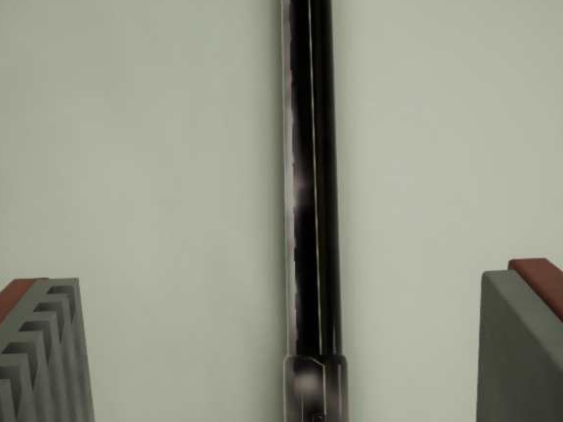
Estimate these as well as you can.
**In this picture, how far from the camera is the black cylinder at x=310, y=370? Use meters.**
~0.142 m

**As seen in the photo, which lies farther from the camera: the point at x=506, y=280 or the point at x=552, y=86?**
The point at x=552, y=86

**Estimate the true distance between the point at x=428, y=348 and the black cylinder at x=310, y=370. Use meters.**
~0.028 m

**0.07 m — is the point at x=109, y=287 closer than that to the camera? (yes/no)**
No

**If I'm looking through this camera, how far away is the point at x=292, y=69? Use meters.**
~0.155 m

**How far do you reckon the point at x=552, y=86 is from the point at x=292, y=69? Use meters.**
~0.058 m

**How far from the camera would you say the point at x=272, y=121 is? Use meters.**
~0.163 m

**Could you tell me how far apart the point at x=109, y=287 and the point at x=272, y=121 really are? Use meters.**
~0.049 m

